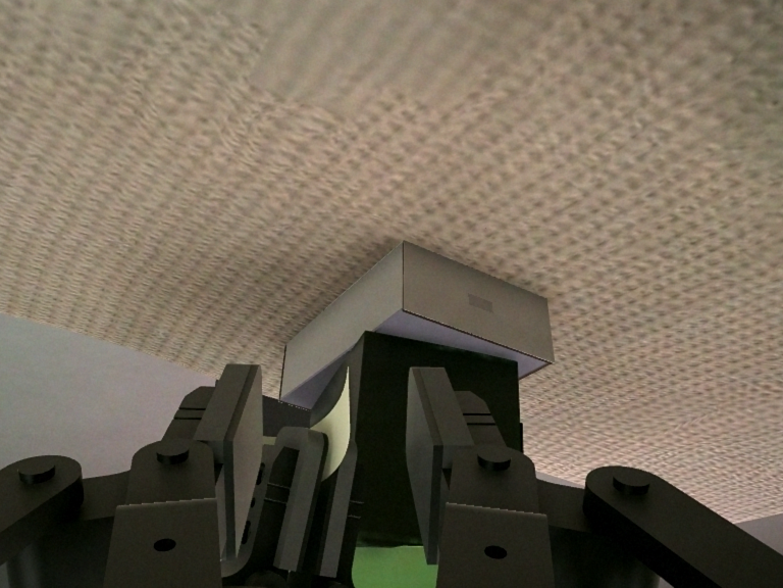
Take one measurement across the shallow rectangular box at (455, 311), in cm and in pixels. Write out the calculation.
True size ≈ 14.2 cm
Edges: (297, 334), (545, 298)
Apparent size = √((545 - 297)² + (334 - 298)²) = 251 px
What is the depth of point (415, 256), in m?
0.38
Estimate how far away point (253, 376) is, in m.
0.15
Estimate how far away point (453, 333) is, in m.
0.37
